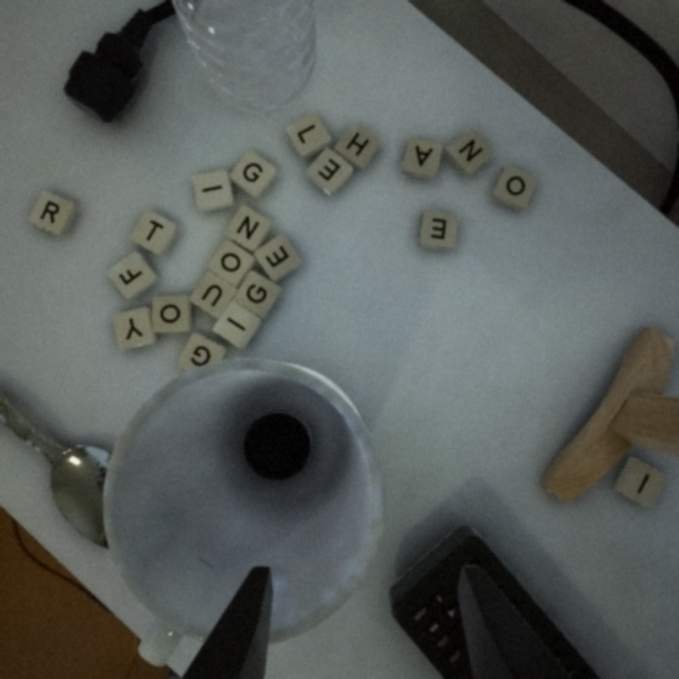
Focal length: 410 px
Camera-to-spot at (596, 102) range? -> 0.274 m
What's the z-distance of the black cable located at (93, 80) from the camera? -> 0.207 m
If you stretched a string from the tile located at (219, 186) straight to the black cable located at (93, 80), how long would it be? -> 0.079 m
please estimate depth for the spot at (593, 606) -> 0.211 m
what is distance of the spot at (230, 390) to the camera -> 0.189 m
